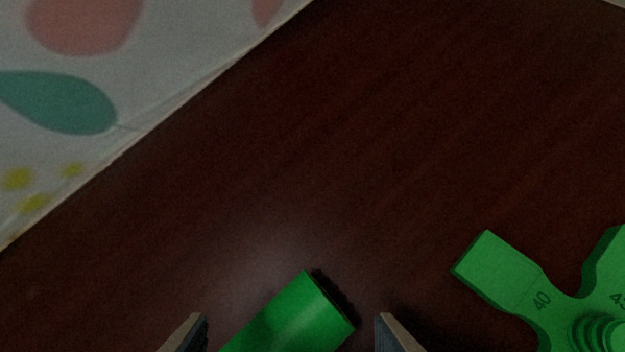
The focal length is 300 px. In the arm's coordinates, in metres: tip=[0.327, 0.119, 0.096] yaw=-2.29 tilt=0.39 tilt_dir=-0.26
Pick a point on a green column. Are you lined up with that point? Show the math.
Green column: at (318, 326)
Spot straight below the gripper: (298, 324)
Offset right in the image ≈ 0.010 m
Offset up in the image ≈ -0.001 m
Image right, in the arm's axes = (cos(yaw), sin(yaw)) = (cos(-2.29), sin(-2.29)) = (-0.659, -0.752)
Image up, in the arm's axes = (-sin(yaw), cos(yaw)) = (0.752, -0.659)
Move = offset right · image right + offset up · image up = 0.010 · (-0.659, -0.752) + (-0.001) · (0.752, -0.659) = (-0.007, -0.007) m
Target = tip + move = (0.327, 0.119) + (-0.007, -0.007) = (0.320, 0.112) m
Distance to move = √((-0.007)² + (-0.007)²) = 0.010 m
Lined up (within 0.02 m)? 0.010 < 0.02, so yes
